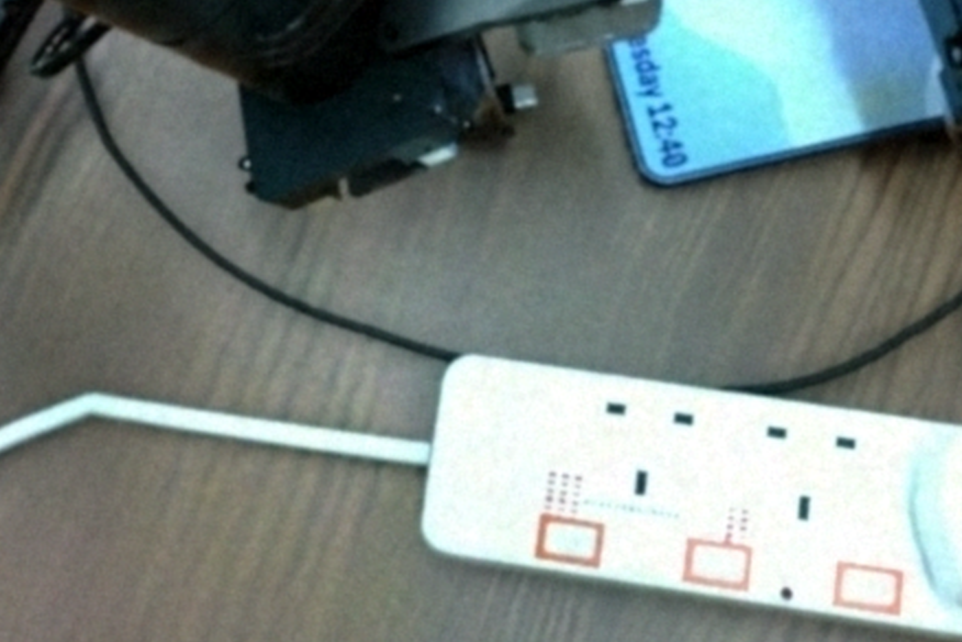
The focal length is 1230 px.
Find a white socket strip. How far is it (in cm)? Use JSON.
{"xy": [695, 473], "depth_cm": 39.4}
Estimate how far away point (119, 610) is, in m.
0.41
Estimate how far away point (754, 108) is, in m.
0.45
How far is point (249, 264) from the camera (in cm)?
45.2
